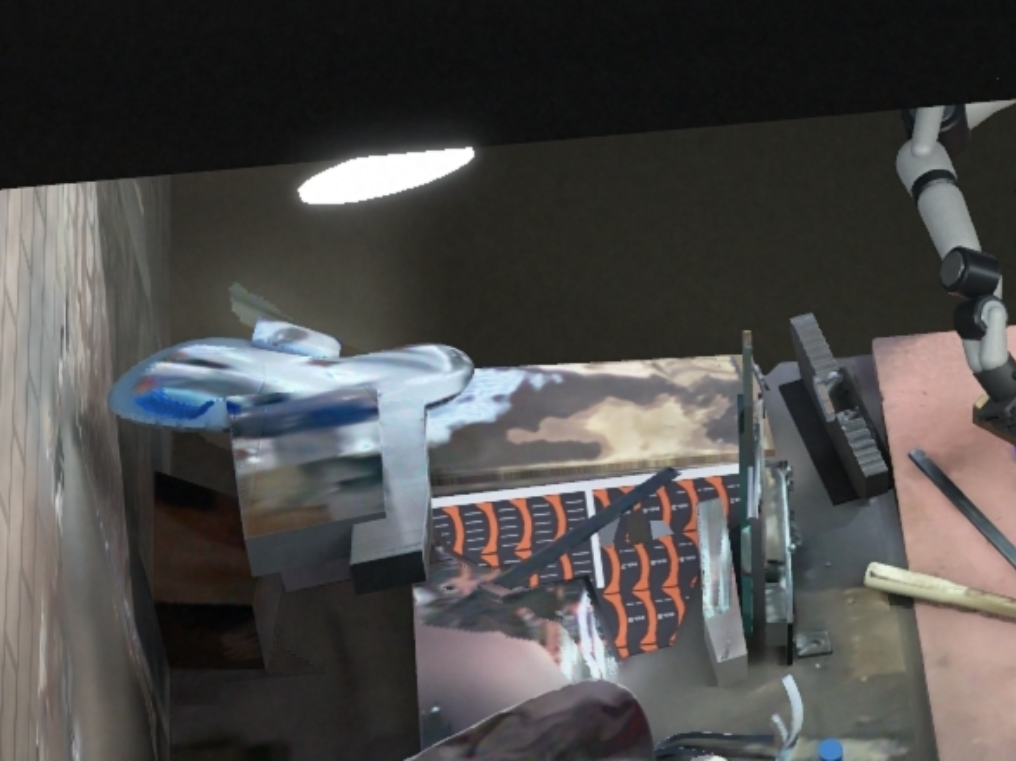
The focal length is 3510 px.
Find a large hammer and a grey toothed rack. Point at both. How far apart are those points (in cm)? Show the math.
Large hammer: at (916, 583), depth ~ 460.7 cm
Grey toothed rack: at (826, 400), depth ~ 476.6 cm
Offset in the image plane ~ 26.3 cm
Depth offset = 476.6 - 460.7 = 15.9 cm
Total distance = sqrt(offset in the image plane**2 + depth offset**2) = sqrt(26.3**2 + 15.9**2) = 30.7 cm
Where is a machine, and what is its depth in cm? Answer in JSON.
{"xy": [303, 459], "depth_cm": 473.4}
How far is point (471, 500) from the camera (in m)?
4.783
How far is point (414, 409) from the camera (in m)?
4.802
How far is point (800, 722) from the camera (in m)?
4.492
